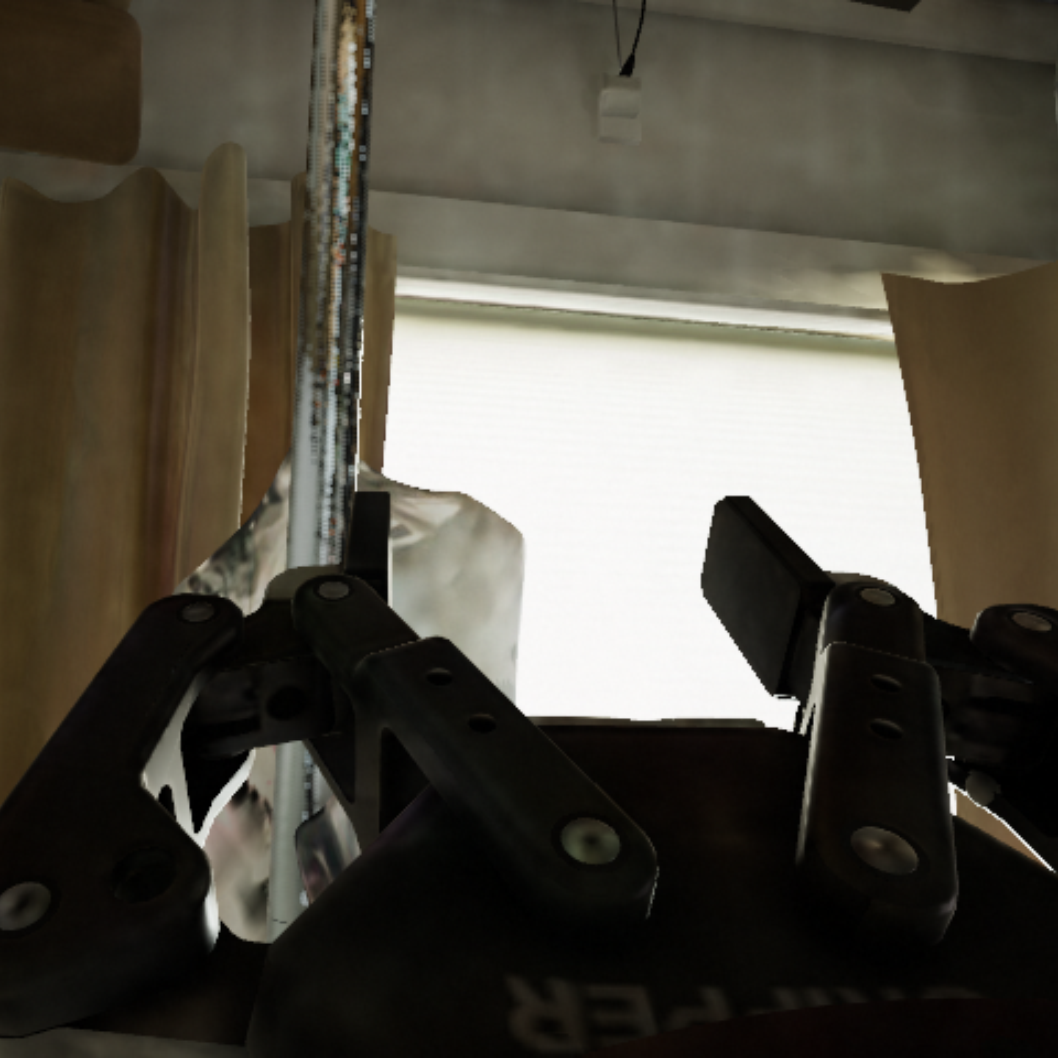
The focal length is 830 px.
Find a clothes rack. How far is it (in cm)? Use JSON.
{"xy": [344, 23], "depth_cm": 32.5}
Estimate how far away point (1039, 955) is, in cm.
7.1
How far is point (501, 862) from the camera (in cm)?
7.5
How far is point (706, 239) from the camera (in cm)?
139.7
